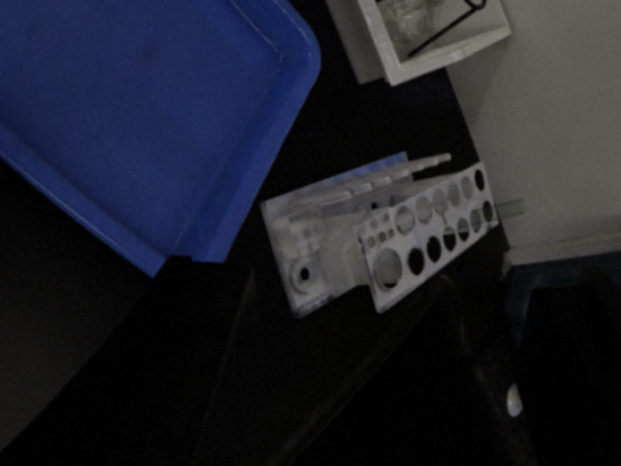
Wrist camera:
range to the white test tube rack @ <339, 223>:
17.5 inches.
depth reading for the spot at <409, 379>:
30.1 inches.
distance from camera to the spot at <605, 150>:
24.1 inches.
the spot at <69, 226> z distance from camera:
12.9 inches.
